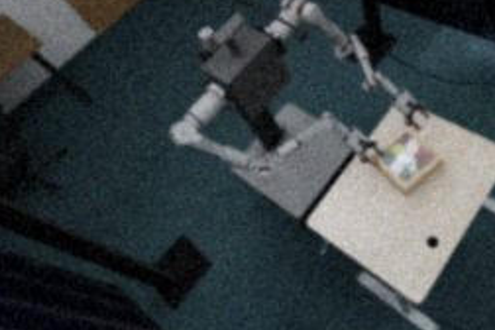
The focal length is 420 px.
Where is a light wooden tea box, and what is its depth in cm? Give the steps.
Location: (405, 162)
Opposite edges: (388, 141), (425, 179)
Apparent size = sqrt((425 - 388)^2 + (179 - 141)^2) = 53 px
Real size ≈ 24.3 cm
Distance from the camera = focal length * real size / apparent size = 420 * 24.3 / 53 = 192.6 cm
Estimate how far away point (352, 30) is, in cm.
347.4
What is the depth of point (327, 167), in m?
2.408
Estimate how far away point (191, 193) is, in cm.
299.9
